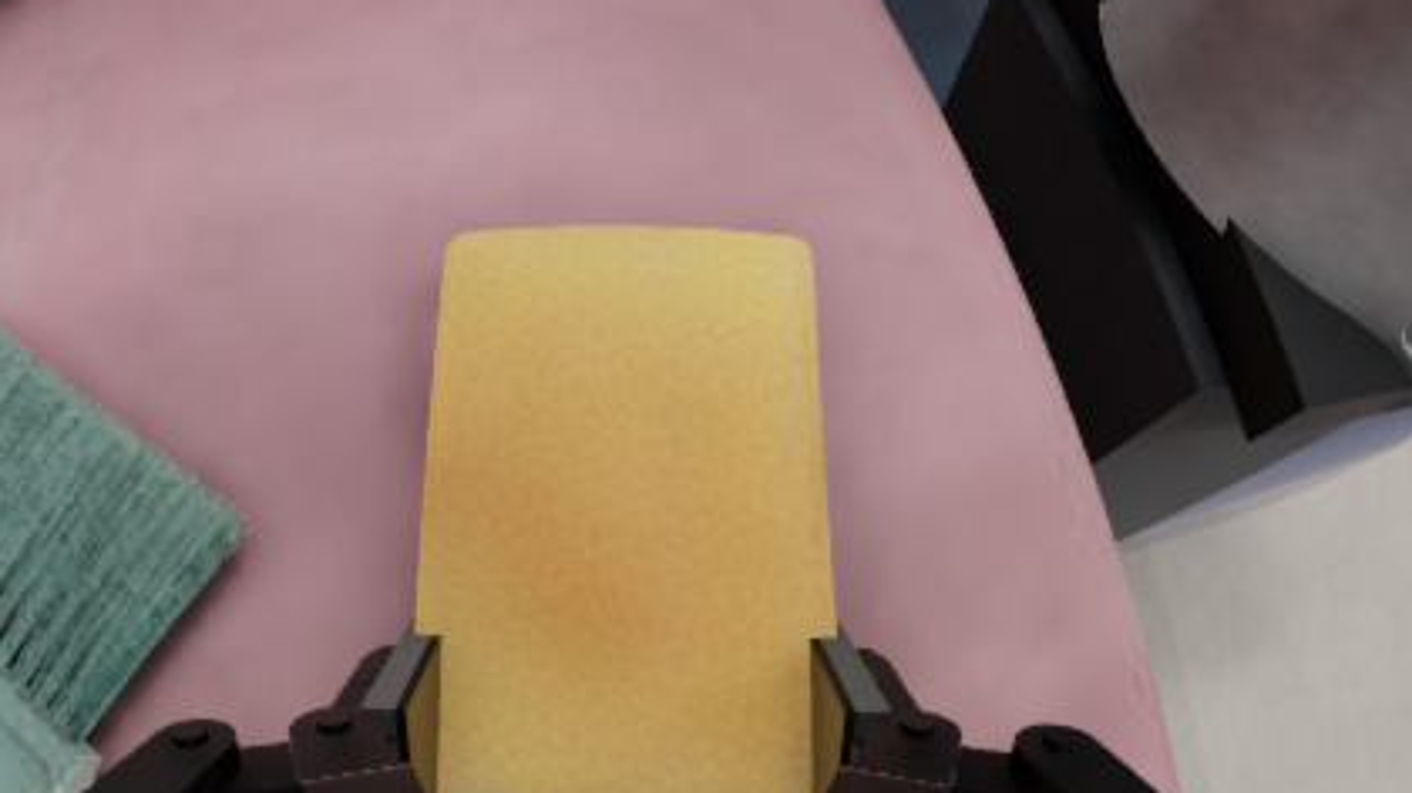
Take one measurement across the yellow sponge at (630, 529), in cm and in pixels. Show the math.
Real span ≈ 6.8 cm
Opposite edges: (421, 529), (830, 529)
Span in the image = 830 − 421 = 409 px
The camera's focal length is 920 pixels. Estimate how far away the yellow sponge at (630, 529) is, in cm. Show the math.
Depth = focal length × real span ÷ span in the image = 920 × 6.8 ÷ 409 = 15.3 cm
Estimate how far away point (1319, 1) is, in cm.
12.7
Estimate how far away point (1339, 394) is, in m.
0.16
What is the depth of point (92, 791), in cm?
9.3
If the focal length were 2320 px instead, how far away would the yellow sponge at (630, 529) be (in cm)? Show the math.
Depth = focal length × real span ÷ span in the image = 2320 × 6.8 ÷ 409 = 38.6 cm
